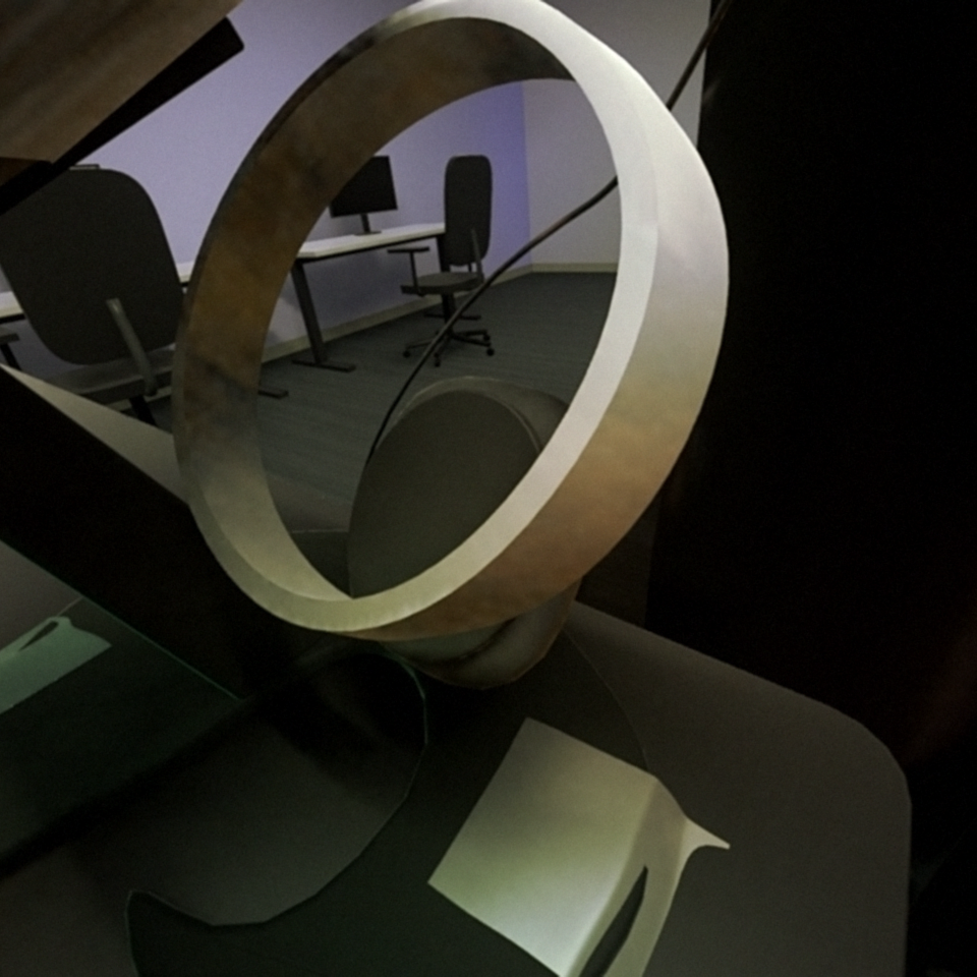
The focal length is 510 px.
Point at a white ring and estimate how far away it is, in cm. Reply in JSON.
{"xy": [438, 589], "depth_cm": 5.4}
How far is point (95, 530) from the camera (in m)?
0.097
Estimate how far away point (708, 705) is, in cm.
13.2
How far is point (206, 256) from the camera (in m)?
0.087
